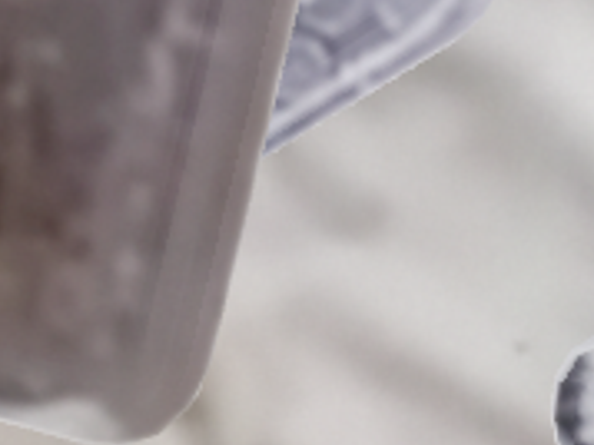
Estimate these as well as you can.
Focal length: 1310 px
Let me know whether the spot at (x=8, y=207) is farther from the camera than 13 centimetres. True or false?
true

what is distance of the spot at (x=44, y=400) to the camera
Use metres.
The spot at (x=44, y=400) lies at roughly 0.175 metres from the camera.

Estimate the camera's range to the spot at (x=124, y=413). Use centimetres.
The spot at (x=124, y=413) lies at roughly 17.5 centimetres from the camera.

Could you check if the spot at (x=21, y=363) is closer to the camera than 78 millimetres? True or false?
false

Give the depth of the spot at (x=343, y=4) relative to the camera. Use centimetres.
The spot at (x=343, y=4) appears at a camera distance of 21.6 centimetres.

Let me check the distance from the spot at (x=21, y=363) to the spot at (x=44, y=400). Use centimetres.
Between the spot at (x=21, y=363) and the spot at (x=44, y=400), the distance is 0.6 centimetres.

